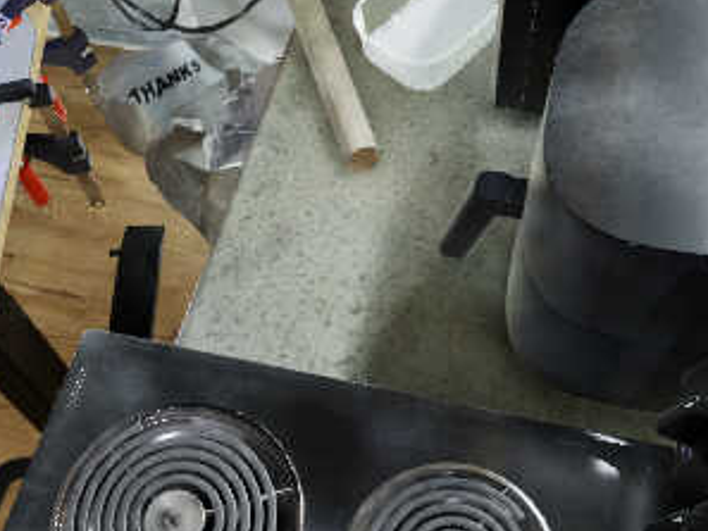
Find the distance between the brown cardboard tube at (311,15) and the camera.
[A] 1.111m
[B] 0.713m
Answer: [A]
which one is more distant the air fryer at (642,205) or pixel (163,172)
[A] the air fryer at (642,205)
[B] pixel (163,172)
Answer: [B]
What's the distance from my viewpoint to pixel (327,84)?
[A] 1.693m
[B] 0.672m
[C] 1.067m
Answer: [C]
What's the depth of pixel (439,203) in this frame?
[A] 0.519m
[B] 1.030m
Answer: [B]
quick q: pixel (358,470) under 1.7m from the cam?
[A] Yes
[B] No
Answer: [A]
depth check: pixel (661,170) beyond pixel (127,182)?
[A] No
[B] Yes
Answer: [A]
